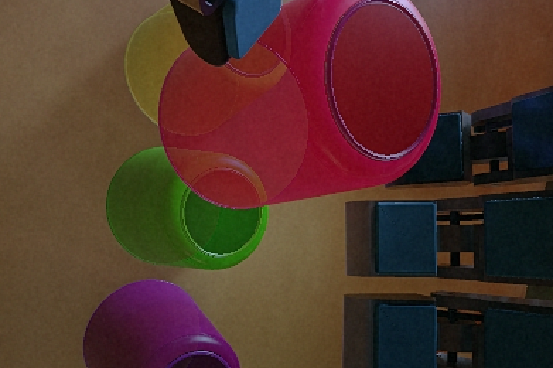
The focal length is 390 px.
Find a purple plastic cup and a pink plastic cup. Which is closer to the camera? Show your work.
Purple plastic cup: at (143, 331), depth ≈ 19.8 cm
Pink plastic cup: at (272, 132), depth ≈ 11.0 cm
Comparison: 11.0 < 19.8
Answer: pink plastic cup
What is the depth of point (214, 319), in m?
0.28
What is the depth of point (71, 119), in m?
0.23
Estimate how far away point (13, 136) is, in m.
0.21
